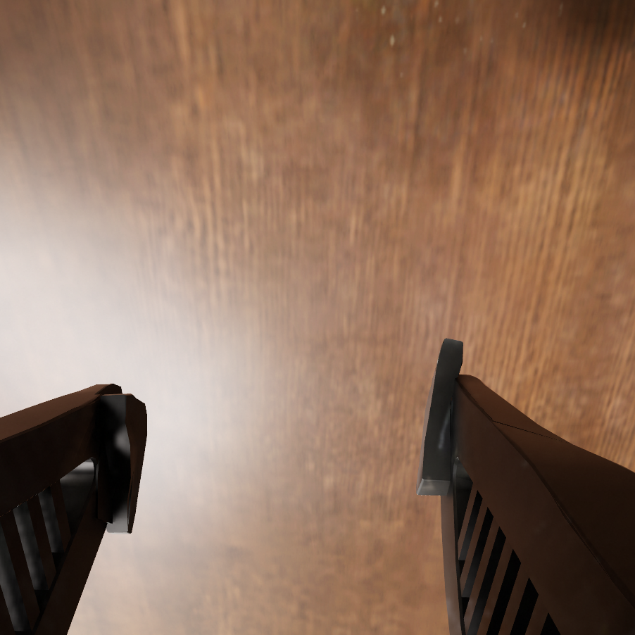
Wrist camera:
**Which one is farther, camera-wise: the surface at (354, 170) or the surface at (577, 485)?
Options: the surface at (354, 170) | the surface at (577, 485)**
the surface at (354, 170)

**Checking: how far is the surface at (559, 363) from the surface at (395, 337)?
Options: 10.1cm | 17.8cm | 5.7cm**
5.7cm

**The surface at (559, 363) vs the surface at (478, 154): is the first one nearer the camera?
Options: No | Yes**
No

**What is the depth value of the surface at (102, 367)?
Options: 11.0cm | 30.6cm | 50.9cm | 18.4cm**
18.4cm

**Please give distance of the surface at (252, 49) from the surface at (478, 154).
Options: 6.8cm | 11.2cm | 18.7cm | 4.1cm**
6.8cm

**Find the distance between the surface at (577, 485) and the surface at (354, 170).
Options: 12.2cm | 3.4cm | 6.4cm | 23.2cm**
12.2cm

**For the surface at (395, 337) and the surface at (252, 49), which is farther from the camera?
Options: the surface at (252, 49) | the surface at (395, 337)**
the surface at (395, 337)

